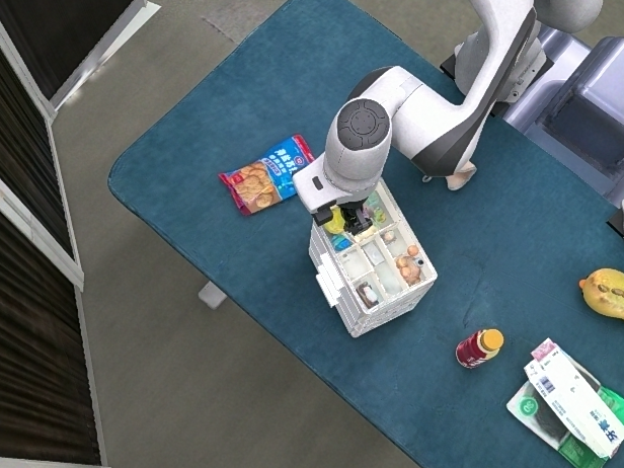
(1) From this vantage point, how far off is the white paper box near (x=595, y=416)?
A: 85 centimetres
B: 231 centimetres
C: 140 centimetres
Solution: C
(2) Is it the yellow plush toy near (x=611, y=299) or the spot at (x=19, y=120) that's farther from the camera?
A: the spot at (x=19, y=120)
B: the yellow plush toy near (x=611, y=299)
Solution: A
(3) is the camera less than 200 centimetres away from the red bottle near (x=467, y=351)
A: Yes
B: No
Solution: A
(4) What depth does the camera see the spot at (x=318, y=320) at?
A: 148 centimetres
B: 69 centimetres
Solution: A
